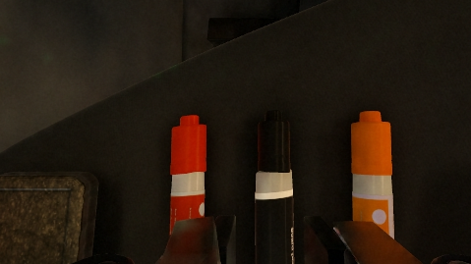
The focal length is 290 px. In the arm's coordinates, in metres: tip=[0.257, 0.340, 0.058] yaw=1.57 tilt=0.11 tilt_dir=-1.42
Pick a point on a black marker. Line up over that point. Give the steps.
Black marker: at (270, 195)
Going straight down, the gripper lands at: (271, 223)
Offset right in the image ≈ 0.000 m
Offset up in the image ≈ 0.013 m
Image right, in the arm's axes = (cos(yaw), sin(yaw)) = (cos(1.57), sin(1.57)) = (0.001, 1.000)
Image up, in the arm's axes = (-sin(yaw), cos(yaw)) = (-1.000, 0.001)
Move = offset right * image right + offset up * image up = 0.000 * (0.001, 1.000) + 0.013 * (-1.000, 0.001) = (-0.013, 0.000) m
New position = tip + move = (0.257, 0.340) + (-0.013, 0.000) = (0.244, 0.340) m
Distance to move = sqrt((-0.013)^2 + 0.000^2) = 0.013 m
Lined up before moving (within 0.02 m)? 0.013 < 0.02, so yes
